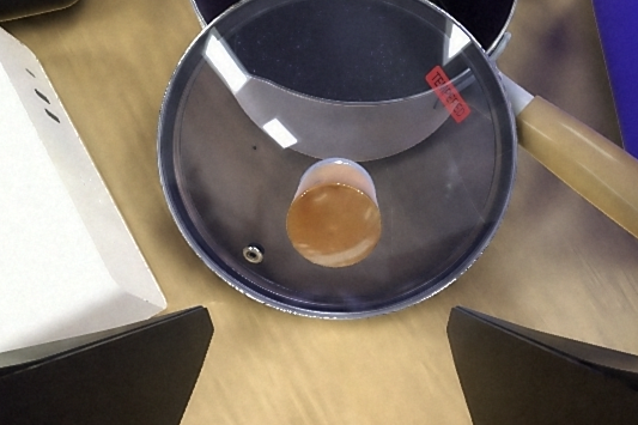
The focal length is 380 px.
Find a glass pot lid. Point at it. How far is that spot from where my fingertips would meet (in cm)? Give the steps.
Where the fingertips would meet: at (329, 317), depth ≈ 12.0 cm
Glass pot lid: at (332, 201), depth ≈ 13.8 cm
Ahead = object depth - fingertip depth = 13.8 - 12.0 = 1.8 cm
Right of the fingertips ≈ 0.0 cm
Down from the fingertips ≈ -3.7 cm
Straight-line distance = √(ahead² + right² + down²) = √(1.8² + 0.0² + (-3.7)²) = 4.1 cm
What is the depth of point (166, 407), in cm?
9.3
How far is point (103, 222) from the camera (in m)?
0.201
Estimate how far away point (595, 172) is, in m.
0.165
